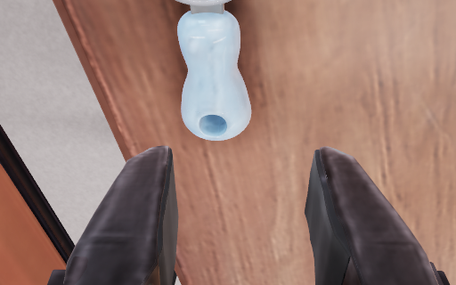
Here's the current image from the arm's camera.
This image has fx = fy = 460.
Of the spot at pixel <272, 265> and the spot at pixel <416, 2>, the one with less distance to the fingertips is the spot at pixel <416, 2>.
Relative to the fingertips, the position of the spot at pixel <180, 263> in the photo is lower.
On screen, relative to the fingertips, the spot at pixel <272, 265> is lower.
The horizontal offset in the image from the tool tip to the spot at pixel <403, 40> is 51 mm to the right.
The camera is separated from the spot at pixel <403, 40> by 142 mm.
